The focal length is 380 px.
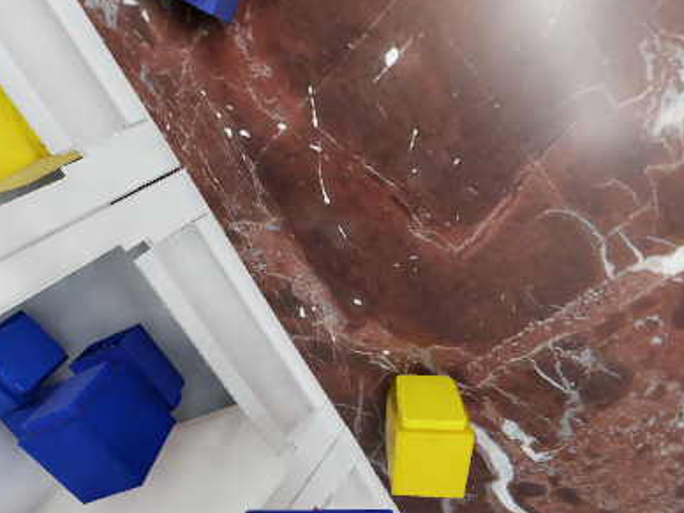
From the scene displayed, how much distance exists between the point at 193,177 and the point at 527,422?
0.20 metres

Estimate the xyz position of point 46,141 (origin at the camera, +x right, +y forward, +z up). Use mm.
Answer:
(-76, 92, 30)

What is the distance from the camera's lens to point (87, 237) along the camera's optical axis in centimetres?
9.7

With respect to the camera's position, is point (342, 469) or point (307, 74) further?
point (342, 469)

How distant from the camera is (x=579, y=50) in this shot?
12.7 cm

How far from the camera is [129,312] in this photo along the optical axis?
169 mm

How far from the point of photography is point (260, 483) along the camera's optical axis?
0.14m

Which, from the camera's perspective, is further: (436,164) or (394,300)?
(394,300)

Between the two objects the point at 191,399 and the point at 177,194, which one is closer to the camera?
the point at 177,194

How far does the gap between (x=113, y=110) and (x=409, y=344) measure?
5.82 inches

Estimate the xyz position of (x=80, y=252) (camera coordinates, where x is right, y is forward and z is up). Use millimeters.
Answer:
(-70, 96, 1)

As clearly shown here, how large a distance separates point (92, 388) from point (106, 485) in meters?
0.04

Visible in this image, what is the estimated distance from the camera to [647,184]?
0.475 ft

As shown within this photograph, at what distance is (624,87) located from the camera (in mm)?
131

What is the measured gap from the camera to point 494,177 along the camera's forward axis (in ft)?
0.47

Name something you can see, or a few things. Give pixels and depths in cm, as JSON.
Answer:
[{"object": "yellow toy brick", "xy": [429, 404], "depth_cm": 16.5}, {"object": "blue toy brick", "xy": [97, 408], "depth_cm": 14.1}]

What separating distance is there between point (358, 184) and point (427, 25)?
0.06 metres

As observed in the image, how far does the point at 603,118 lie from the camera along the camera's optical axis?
0.445 feet
